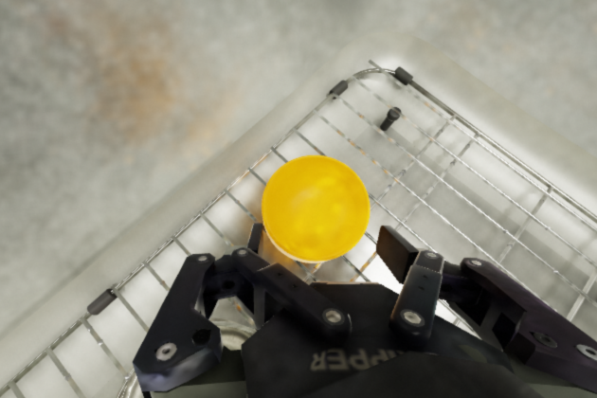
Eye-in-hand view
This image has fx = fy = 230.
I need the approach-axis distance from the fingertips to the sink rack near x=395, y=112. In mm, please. 71
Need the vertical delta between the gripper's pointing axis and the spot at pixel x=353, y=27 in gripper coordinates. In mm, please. up by 149
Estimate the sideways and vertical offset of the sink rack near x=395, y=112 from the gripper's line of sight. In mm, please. right by 77 and up by 83
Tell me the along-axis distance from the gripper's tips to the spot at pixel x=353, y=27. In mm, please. 84
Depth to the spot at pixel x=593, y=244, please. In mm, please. 201
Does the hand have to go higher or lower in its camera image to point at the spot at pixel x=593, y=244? down
